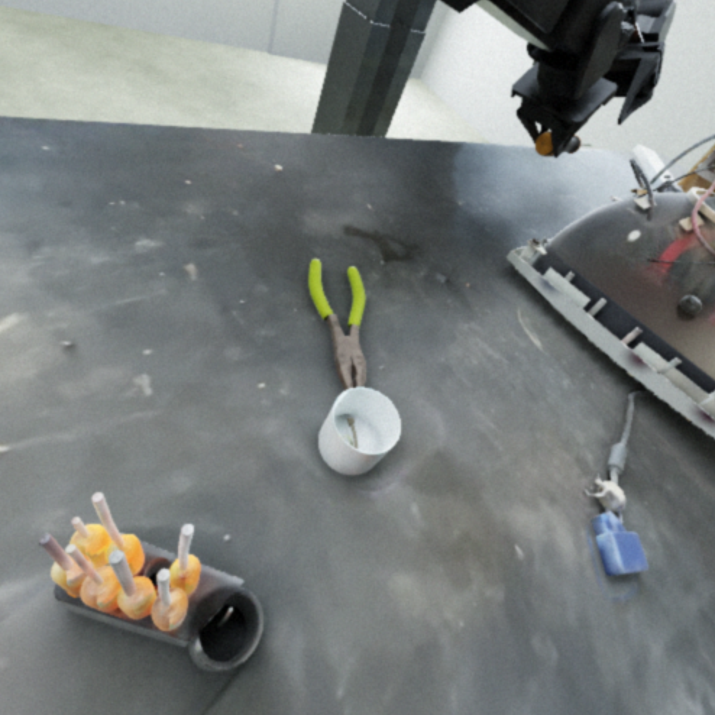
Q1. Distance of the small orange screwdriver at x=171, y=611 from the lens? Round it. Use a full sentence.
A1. The estimated depth of the small orange screwdriver at x=171, y=611 from the camera is 6 inches.

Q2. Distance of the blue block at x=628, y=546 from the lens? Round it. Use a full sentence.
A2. The estimated depth of the blue block at x=628, y=546 from the camera is 13 inches.

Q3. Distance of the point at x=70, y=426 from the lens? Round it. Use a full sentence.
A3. The estimated depth of the point at x=70, y=426 from the camera is 10 inches.

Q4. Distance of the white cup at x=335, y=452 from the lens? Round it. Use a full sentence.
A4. The estimated depth of the white cup at x=335, y=452 from the camera is 11 inches.

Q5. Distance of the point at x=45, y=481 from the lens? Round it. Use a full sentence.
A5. The estimated depth of the point at x=45, y=481 from the camera is 9 inches.

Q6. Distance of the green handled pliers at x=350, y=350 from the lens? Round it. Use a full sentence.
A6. The estimated depth of the green handled pliers at x=350, y=350 from the camera is 14 inches.

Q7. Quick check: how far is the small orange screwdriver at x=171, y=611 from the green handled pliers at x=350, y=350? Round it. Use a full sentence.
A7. The distance separating the small orange screwdriver at x=171, y=611 and the green handled pliers at x=350, y=350 is roughly 9 inches.

